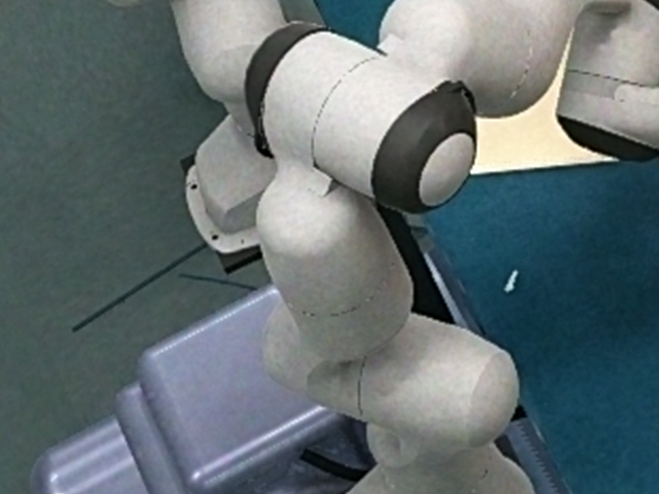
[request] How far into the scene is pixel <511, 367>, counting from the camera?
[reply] 2.23 meters
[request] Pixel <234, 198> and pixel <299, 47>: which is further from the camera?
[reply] pixel <234, 198>
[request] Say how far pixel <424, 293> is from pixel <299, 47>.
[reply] 1.00 meters
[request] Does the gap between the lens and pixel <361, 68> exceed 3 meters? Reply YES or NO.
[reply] NO
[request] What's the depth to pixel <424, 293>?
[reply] 3.01 meters
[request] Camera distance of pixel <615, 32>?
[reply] 2.31 meters
